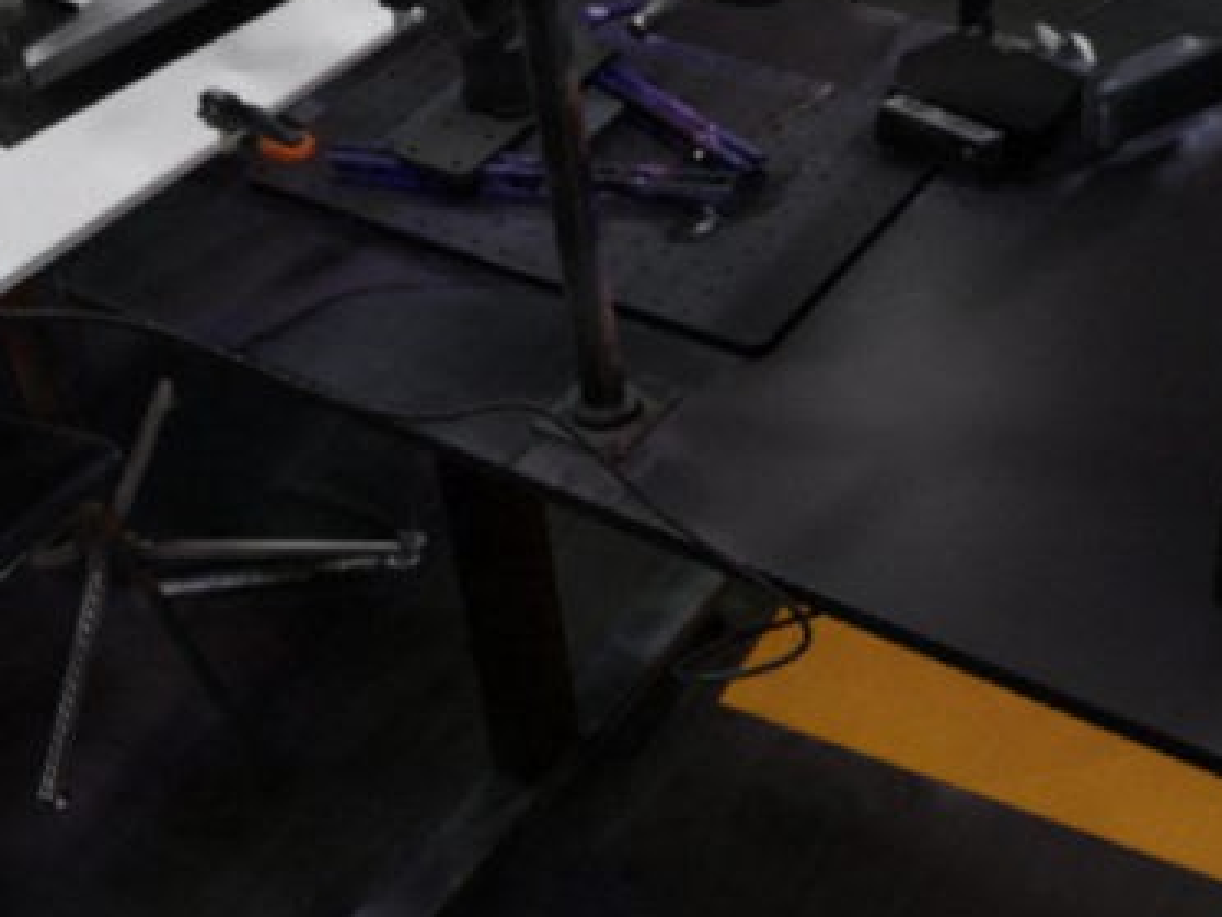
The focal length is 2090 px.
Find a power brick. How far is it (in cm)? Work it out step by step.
Pixel: (1013, 113)
Endpoints: (894, 70), (1060, 142)
Span in the image = √((1060 - 894)² + (142 - 70)²) = 181 px
Actual span ≈ 13.2 cm
Depth = focal length · actual span / span in the image = 2090 · 13.2 / 181 = 152.4 cm
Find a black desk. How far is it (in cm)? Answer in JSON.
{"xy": [941, 363], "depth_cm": 134.6}
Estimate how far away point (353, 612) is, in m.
2.329
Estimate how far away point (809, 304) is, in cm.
139.4
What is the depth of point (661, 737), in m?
2.161
